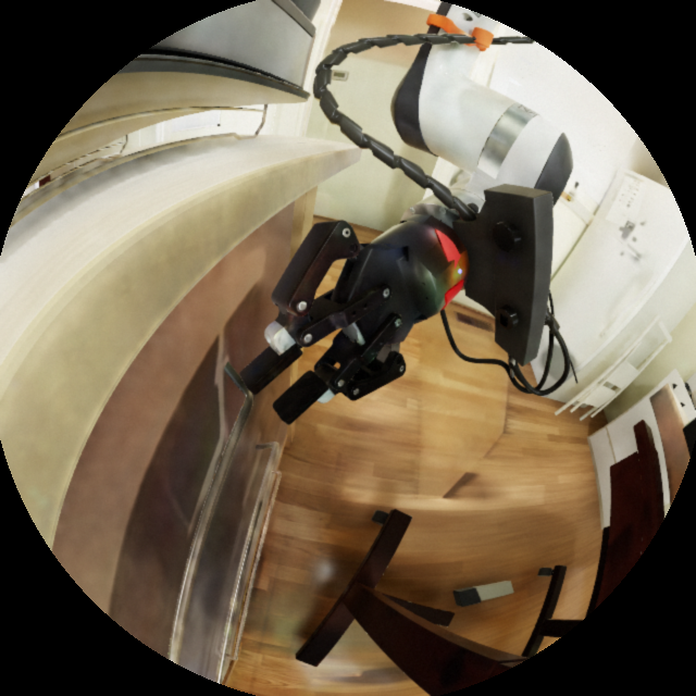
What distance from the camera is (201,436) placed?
0.516 ft

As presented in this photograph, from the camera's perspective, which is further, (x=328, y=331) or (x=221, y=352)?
(x=221, y=352)

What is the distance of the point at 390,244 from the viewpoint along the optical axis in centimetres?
15.0

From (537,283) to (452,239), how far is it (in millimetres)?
68

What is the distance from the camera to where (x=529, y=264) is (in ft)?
0.37

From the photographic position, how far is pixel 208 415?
16.5 cm

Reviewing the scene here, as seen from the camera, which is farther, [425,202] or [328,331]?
[425,202]

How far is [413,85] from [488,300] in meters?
0.20

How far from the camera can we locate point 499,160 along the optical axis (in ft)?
0.42

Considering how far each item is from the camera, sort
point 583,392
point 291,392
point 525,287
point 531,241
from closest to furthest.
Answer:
point 531,241 → point 525,287 → point 291,392 → point 583,392

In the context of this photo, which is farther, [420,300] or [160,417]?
[420,300]

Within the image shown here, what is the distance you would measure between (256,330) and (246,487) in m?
0.23

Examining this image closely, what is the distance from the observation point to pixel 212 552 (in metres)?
0.18

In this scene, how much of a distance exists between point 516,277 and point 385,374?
0.12 m

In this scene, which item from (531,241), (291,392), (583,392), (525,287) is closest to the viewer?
(531,241)

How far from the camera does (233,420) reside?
225mm

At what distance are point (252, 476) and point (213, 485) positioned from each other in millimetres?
249

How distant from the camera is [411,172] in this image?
120mm

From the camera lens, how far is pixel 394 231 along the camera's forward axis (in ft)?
0.52

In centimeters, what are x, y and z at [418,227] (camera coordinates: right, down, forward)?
(4.9, -8.4, 15.5)

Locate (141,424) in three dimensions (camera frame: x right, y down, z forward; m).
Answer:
(-0.100, 0.037, 0.087)

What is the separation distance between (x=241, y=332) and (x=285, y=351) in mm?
86

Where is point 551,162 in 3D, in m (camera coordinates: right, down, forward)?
(0.150, -0.136, 0.100)
